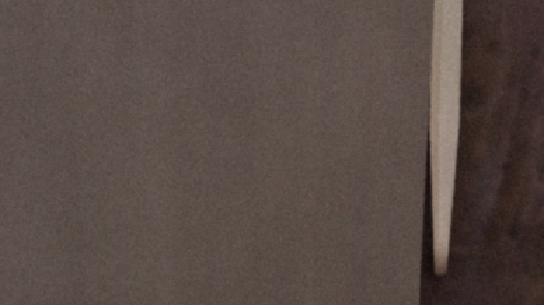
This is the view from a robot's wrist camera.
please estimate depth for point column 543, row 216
197 mm
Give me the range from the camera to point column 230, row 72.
113 mm
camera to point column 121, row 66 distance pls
112 mm
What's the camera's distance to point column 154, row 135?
115 mm
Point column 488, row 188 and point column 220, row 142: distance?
102 mm
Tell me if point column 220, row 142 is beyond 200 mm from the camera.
No
